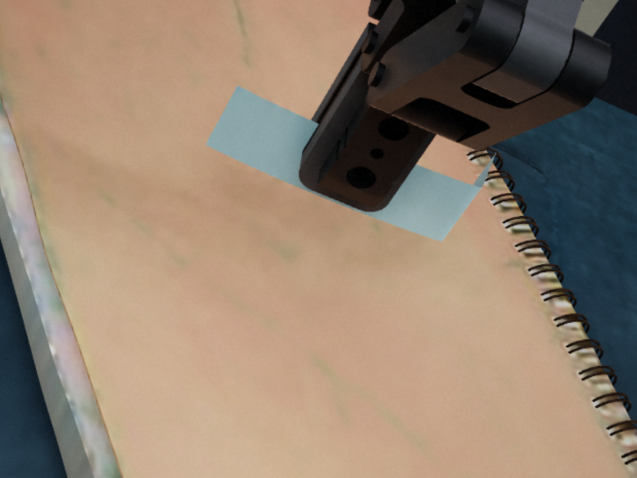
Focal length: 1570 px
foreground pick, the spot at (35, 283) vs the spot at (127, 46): The spot at (35, 283).
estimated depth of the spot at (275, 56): 0.448 m.
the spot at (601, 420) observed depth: 0.401 m.
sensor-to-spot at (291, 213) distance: 0.406 m.
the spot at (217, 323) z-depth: 0.367 m.
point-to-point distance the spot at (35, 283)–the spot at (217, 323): 0.044 m.
